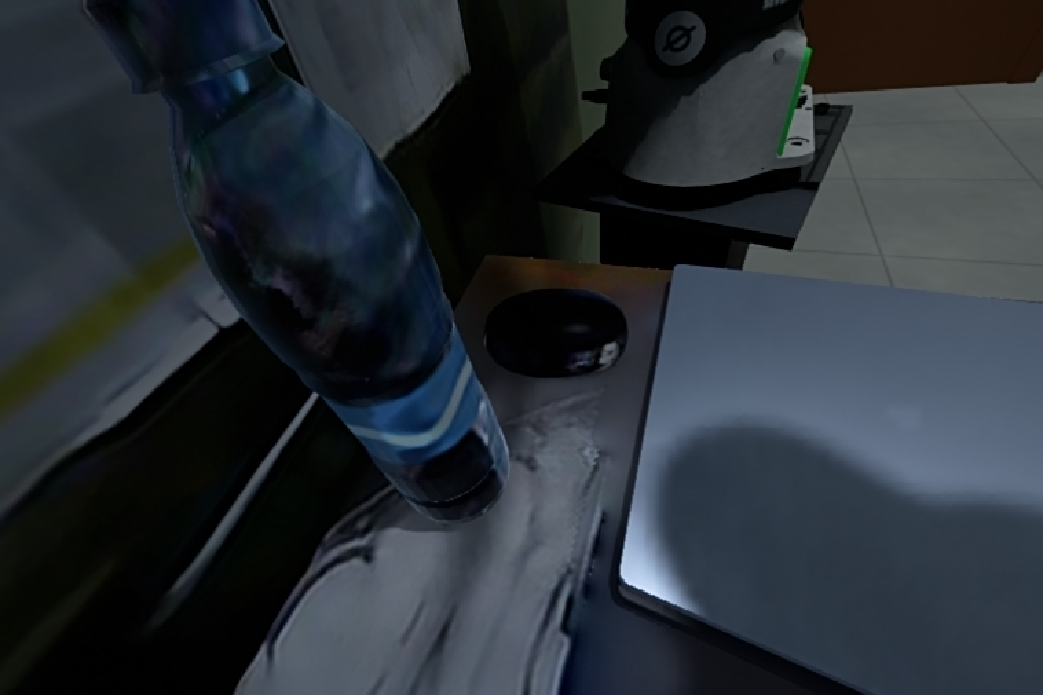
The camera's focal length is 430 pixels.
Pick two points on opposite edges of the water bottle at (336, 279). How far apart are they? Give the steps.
Actual size ≈ 5.5 cm
Edge pixels: (258, 334), (419, 223)
Apparent size = √((419 − 258)² + (334 − 223)²) = 196 px
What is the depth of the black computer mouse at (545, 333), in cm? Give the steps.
Actual size ≈ 9.2 cm
Edge pixels: (483, 333), (628, 333)
Apparent size = 628 − 483 = 145 px
Distance from the camera = focal length × actual size / apparent size = 430 × 9.2 / 145 = 27.3 cm
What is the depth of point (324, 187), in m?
0.101
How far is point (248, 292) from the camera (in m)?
0.108
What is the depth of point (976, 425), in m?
0.193
